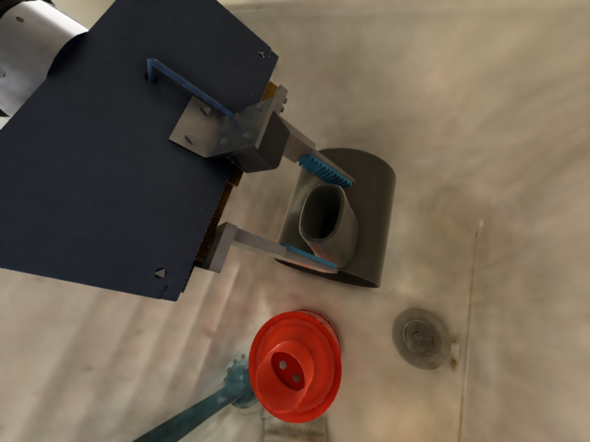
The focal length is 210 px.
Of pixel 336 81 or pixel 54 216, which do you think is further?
pixel 336 81

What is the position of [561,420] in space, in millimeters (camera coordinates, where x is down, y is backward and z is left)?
(158, -169, -210)

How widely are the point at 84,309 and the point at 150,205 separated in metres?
0.159

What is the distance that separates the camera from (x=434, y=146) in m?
0.277

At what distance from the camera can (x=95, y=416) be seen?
0.614ft

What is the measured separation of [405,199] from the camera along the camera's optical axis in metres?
0.349

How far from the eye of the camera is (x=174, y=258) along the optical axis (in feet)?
0.308

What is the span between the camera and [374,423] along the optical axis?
0.870 ft

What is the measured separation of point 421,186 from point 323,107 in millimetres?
194

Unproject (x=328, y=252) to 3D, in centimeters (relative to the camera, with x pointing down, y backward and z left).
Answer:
(2.5, -17.1, -2.7)

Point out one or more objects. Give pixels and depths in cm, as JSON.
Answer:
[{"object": "red container", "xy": [316, 388], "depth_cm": 21.7}]

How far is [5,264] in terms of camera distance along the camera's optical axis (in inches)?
2.70

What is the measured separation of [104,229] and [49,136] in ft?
0.125

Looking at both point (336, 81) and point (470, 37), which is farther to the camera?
point (336, 81)

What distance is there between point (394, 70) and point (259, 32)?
0.487 feet

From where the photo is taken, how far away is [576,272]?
7.33 inches

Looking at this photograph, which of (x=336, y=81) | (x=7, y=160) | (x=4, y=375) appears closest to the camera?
(x=7, y=160)

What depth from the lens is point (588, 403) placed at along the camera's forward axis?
0.156m
